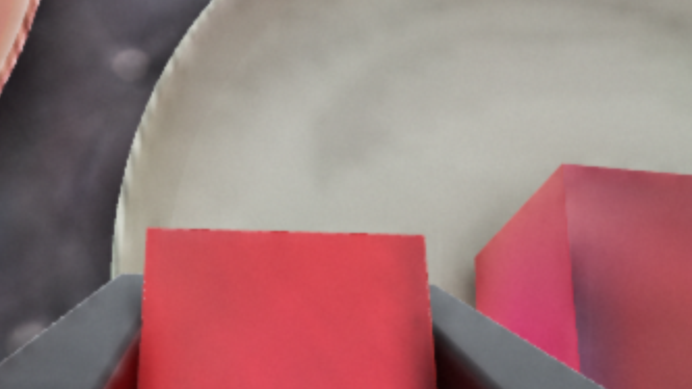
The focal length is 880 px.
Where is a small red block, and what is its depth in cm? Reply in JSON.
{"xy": [267, 348], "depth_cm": 8.9}
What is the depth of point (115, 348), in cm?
8.1
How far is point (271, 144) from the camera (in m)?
0.195
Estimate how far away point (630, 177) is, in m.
0.141
